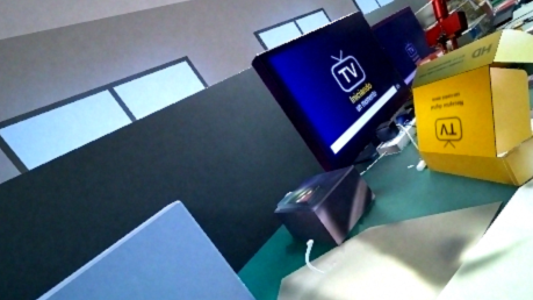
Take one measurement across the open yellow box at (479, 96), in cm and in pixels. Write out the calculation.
True size ~ 28.7 cm
Opposite edges: (458, 48), (519, 185)
Size in the image = sqrt((519 - 458)**2 + (185 - 48)**2) = 150 px
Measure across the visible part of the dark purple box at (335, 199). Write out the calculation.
True size ~ 28.4 cm
Opposite edges: (296, 239), (360, 174)
Size in the image = sqrt((360 - 296)**2 + (239 - 174)**2) = 91 px
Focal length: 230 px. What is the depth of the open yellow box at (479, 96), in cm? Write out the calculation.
Depth = focal length * true size / size in the image = 230 * 28.7 / 150 = 44.0 cm
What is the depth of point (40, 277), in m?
0.564
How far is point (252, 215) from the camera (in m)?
0.863
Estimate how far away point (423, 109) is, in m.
0.567
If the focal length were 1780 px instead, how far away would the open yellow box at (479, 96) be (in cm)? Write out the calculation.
Depth = focal length * true size / size in the image = 1780 * 28.7 / 150 = 340.6 cm
